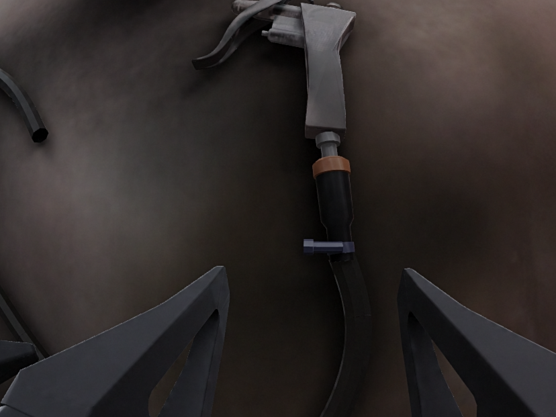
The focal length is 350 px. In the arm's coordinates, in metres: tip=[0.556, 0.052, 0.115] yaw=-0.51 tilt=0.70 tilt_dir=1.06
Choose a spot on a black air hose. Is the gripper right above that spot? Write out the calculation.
Black air hose: pixel (354, 330)
Going straight down, the gripper lands at: (313, 278)
Offset right in the image ≈ 0.022 m
Offset up in the image ≈ -0.028 m
Image right, in the arm's axes = (cos(yaw), sin(yaw)) = (cos(-0.51), sin(-0.51)) = (0.873, -0.488)
Image up, in the arm's axes = (-sin(yaw), cos(yaw)) = (0.488, 0.873)
Move = offset right × image right + offset up × image up = 0.022 × (0.873, -0.488) + (-0.028) × (0.488, 0.873) = (0.006, -0.035) m
Target = tip + move = (0.556, 0.052) + (0.006, -0.035) = (0.562, 0.017) m
Distance to move = √(0.006² + (-0.035)²) = 0.036 m
Lined up (within 0.02 m)? 0.036 ≥ 0.02, so no
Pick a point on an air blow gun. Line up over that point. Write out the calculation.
Air blow gun: pixel (314, 23)
Going straight down, the gripper lands at: (313, 278)
Offset right in the image ≈ 0.000 m
Offset up in the image ≈ 0.159 m
Image right, in the arm's axes = (cos(yaw), sin(yaw)) = (cos(-0.51), sin(-0.51)) = (0.873, -0.488)
Image up, in the arm's axes = (-sin(yaw), cos(yaw)) = (0.488, 0.873)
Move = offset right × image right + offset up × image up = 0.000 × (0.873, -0.488) + 0.159 × (0.488, 0.873) = (0.078, 0.139) m
Target = tip + move = (0.556, 0.052) + (0.078, 0.139) = (0.634, 0.191) m
Distance to move = √(0.078² + 0.139²) = 0.159 m
Already lined up (within 0.02 m)? 0.159 ≥ 0.02, so no
